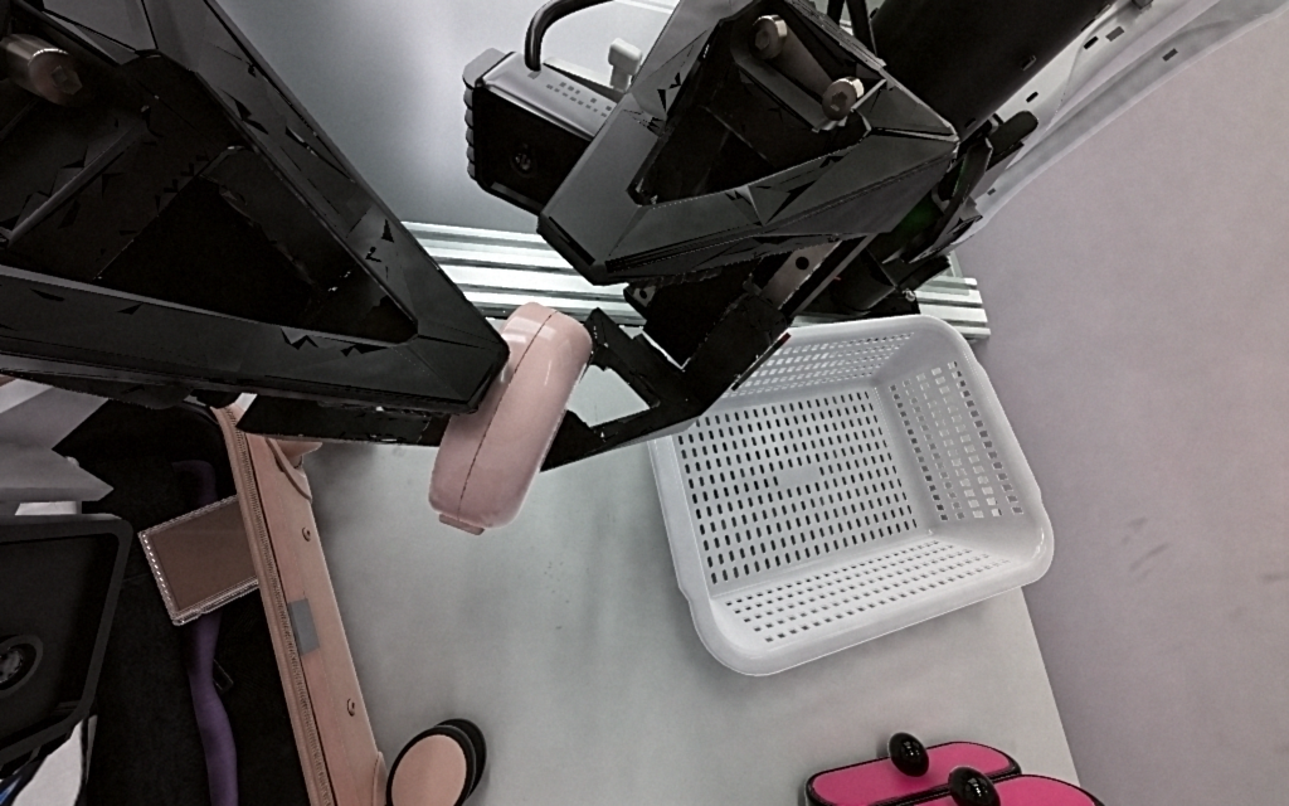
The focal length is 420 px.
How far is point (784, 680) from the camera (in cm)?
39.7
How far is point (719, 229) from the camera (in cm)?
7.0
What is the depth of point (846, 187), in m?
0.076
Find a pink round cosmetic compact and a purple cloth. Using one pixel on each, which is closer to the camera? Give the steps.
Pink round cosmetic compact: pixel (477, 499), depth ~ 8.5 cm
Purple cloth: pixel (222, 748), depth ~ 28.3 cm
Comparison: 8.5 < 28.3
Closer to the camera: pink round cosmetic compact
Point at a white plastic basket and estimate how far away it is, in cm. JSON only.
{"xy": [1017, 538], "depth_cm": 39.9}
